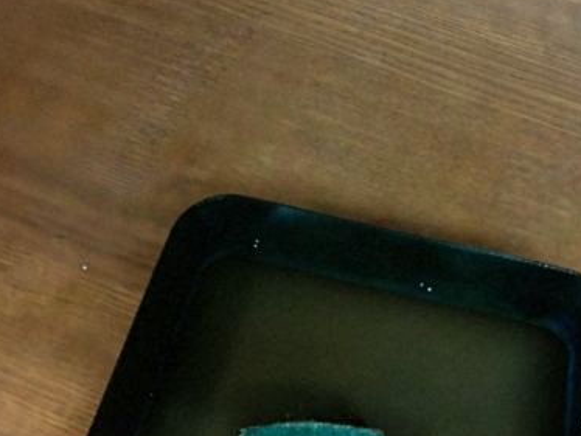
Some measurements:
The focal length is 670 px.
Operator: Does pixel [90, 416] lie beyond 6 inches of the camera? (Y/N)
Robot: Y
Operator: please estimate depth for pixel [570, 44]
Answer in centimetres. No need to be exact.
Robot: 39
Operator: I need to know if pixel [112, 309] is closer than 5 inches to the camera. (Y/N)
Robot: N
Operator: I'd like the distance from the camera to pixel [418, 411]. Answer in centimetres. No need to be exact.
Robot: 27
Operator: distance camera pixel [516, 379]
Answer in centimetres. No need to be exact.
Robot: 28
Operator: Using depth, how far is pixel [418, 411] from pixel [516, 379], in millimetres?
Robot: 46
